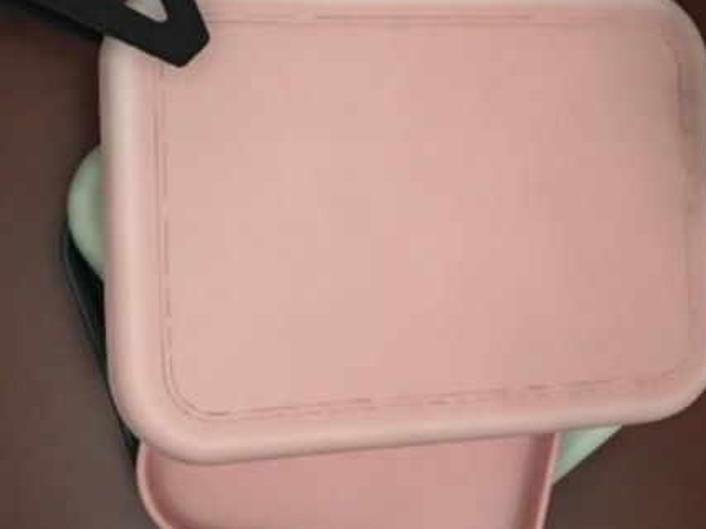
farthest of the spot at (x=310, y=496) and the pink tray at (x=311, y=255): The spot at (x=310, y=496).
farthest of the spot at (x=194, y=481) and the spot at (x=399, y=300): The spot at (x=194, y=481).
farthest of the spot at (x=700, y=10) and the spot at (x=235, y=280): The spot at (x=700, y=10).
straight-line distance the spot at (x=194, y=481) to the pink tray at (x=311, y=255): 13.5 cm.
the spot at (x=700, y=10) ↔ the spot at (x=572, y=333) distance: 21.7 cm.
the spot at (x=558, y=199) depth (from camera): 44.3 cm.
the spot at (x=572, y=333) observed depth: 44.4 cm.
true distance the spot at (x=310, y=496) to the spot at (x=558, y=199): 16.4 cm.
